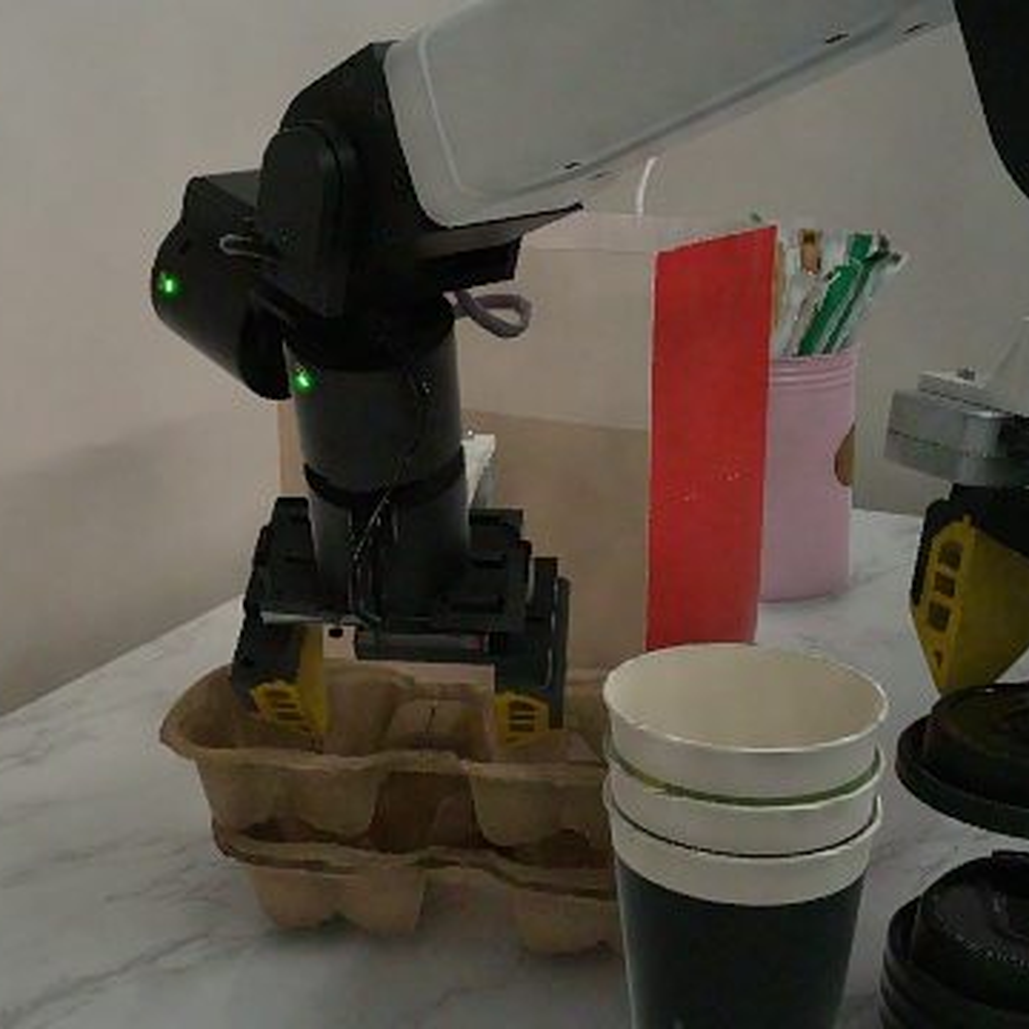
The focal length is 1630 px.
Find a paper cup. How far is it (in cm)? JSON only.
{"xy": [698, 724], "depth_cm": 56.8}
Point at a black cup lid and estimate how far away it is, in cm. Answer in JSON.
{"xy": [990, 778], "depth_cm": 51.9}
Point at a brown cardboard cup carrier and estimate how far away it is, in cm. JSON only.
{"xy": [553, 913], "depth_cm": 63.0}
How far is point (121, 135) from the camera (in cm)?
97.4
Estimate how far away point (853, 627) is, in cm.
96.9
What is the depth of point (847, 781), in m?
0.49
